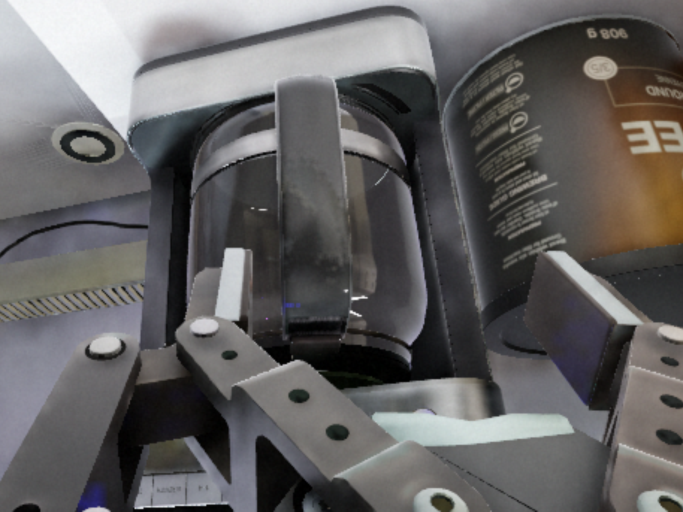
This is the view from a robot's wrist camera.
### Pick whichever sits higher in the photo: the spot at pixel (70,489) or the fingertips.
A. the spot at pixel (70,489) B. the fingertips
B

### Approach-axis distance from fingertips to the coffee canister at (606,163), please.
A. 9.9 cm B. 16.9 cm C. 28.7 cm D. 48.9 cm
B

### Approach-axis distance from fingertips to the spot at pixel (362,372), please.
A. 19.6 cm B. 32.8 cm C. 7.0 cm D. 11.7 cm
D

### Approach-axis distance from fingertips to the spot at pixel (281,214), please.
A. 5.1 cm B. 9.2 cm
B

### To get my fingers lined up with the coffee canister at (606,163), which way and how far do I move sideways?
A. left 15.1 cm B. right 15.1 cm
B

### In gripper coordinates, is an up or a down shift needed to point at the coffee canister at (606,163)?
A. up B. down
B

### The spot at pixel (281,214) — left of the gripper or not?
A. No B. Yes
B

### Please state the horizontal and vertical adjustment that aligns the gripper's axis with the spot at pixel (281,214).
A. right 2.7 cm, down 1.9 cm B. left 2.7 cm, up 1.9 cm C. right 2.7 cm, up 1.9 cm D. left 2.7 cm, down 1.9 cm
D

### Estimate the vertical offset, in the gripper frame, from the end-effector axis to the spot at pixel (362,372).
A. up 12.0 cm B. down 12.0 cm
B

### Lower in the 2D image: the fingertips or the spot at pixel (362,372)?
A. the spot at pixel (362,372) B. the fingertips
A

